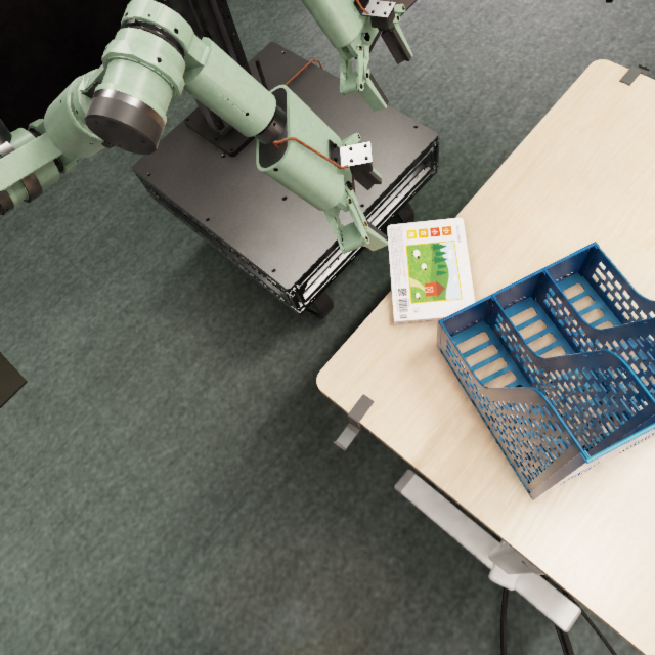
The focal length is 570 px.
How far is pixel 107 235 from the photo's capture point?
1.87 meters

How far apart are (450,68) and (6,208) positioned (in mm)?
1677

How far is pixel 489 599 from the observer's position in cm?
128.9

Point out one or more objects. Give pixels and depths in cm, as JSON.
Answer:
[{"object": "white picture book", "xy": [419, 294], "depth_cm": 89.5}]

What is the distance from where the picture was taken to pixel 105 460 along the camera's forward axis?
61.53 inches

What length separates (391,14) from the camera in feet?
2.28

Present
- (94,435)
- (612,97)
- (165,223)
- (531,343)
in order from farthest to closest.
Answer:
(165,223) → (94,435) → (612,97) → (531,343)

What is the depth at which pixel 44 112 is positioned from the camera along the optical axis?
2.01 meters

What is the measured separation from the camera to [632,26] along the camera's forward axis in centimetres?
188.9

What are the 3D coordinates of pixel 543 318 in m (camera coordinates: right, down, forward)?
(0.325, -0.013, 0.857)

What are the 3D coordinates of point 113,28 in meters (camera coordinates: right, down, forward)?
(-0.758, -1.058, 2.020)

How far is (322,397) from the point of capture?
1.54 meters

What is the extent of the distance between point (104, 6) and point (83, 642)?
195.8 centimetres

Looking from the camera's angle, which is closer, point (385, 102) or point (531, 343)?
point (385, 102)

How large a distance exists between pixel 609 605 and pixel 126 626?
1.14 meters

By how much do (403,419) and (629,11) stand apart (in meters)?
1.84

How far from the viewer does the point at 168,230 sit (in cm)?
184.4

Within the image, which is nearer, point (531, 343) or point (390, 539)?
point (531, 343)
